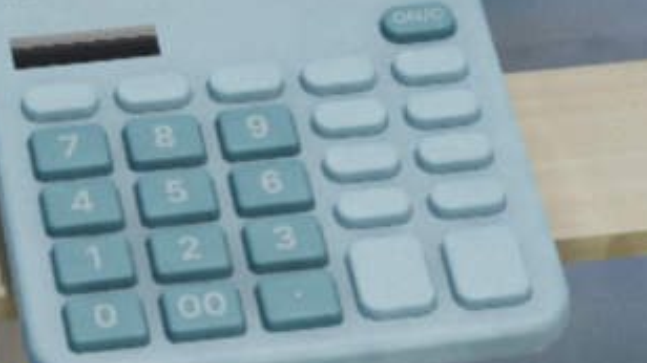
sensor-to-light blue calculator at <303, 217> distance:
111.5 centimetres.
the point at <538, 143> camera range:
116.5 centimetres.
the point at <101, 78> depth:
114.5 centimetres.
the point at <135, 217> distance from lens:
111.6 centimetres.
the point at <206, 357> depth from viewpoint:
108.8 centimetres.
